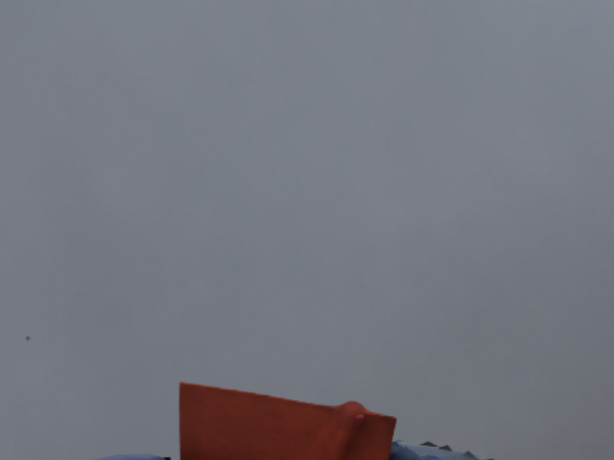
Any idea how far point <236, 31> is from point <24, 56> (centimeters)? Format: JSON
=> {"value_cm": 17.1}
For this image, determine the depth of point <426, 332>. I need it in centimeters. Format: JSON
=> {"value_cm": 68.6}
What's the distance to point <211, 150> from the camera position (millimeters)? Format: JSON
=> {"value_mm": 576}
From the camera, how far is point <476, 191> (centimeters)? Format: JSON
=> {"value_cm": 70.4}
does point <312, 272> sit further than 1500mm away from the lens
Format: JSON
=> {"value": false}
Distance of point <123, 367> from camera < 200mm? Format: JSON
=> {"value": false}
